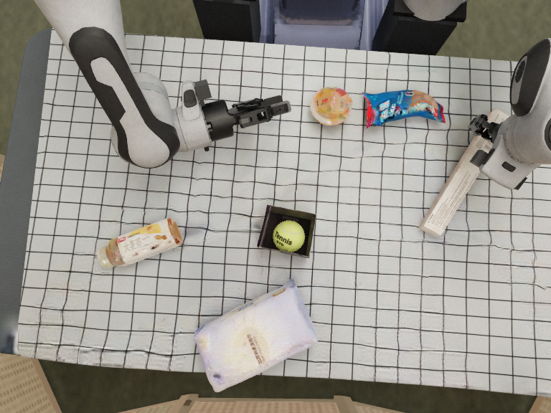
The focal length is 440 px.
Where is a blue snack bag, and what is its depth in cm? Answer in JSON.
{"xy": [417, 105], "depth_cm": 96.0}
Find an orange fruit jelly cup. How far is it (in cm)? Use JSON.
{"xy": [322, 107], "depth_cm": 95.5}
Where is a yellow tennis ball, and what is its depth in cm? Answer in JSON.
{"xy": [285, 239], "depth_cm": 89.5}
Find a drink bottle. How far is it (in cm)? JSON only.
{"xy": [130, 241], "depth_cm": 90.4}
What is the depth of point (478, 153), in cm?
75.9
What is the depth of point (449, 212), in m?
0.930
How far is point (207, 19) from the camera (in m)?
1.138
